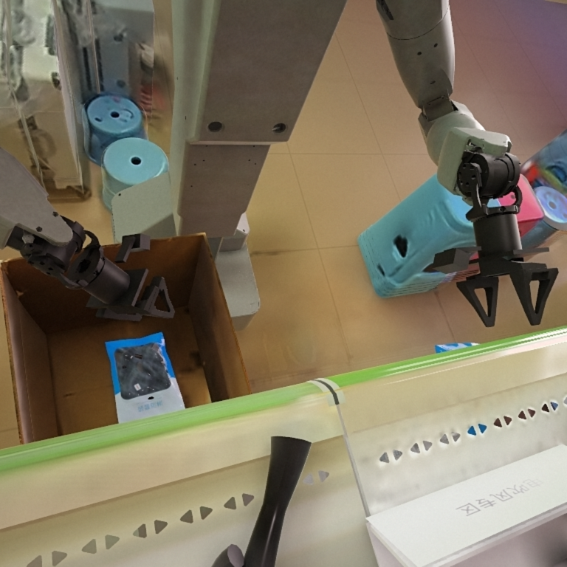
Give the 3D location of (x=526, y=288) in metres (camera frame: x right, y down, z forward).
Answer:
(0.315, 0.006, 0.555)

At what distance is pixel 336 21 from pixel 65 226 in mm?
473

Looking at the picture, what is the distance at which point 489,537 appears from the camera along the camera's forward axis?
0.240m

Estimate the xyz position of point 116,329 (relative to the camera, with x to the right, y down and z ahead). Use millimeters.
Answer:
(-484, 134, 1238)

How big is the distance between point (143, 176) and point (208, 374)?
949 millimetres

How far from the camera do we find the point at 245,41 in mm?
607

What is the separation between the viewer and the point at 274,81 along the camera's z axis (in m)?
0.685

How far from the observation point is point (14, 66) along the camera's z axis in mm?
1324

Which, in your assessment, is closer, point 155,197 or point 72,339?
point 72,339

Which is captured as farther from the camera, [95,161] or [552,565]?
[95,161]

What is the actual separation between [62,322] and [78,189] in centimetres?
89.3

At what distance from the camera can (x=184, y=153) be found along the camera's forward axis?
0.886 metres

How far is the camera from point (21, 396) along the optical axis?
0.800m

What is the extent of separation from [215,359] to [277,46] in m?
0.773

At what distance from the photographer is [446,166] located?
0.705 metres

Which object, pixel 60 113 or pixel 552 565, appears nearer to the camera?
pixel 552 565

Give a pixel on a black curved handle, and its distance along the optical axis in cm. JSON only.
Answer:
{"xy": [262, 548], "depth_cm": 22.2}

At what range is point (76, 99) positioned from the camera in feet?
6.277
